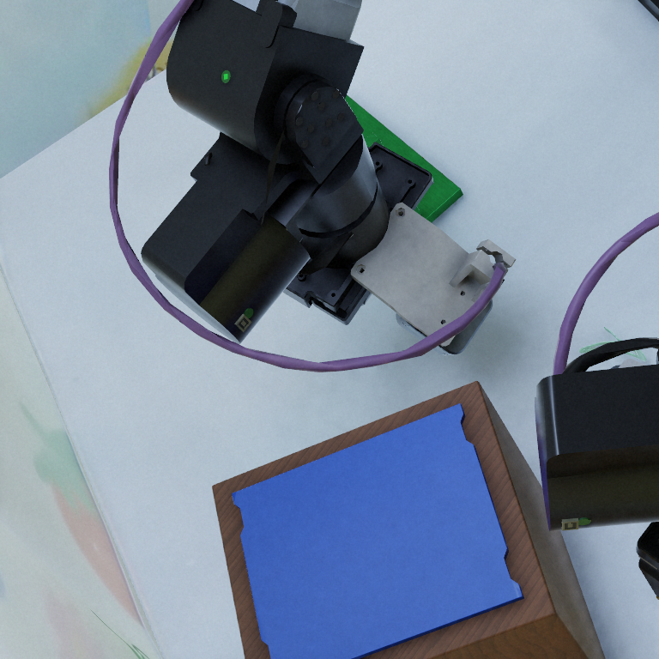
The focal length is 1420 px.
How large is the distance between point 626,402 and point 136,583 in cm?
47.1

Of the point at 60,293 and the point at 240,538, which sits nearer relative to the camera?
the point at 240,538

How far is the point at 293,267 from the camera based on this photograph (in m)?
0.728

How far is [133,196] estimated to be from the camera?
1117 millimetres

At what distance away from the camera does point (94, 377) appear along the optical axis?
1.040 m

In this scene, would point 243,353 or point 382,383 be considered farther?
point 382,383

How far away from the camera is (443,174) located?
1.006m

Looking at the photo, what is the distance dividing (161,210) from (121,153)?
0.079 metres

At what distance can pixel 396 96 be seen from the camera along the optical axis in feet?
3.507

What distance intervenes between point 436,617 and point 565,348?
0.462ft

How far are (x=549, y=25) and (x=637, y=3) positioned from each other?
6.5cm

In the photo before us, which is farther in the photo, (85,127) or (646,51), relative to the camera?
(85,127)

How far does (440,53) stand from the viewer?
3.525ft

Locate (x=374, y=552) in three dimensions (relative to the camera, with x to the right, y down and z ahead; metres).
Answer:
(0.022, 0.110, 0.702)

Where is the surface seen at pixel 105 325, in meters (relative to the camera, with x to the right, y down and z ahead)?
(-0.167, -0.003, 1.061)

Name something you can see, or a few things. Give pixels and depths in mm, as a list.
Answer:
- blue rectangular sheet (433, 543): 693 mm

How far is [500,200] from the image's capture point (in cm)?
98.6

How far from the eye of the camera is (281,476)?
29.28 inches
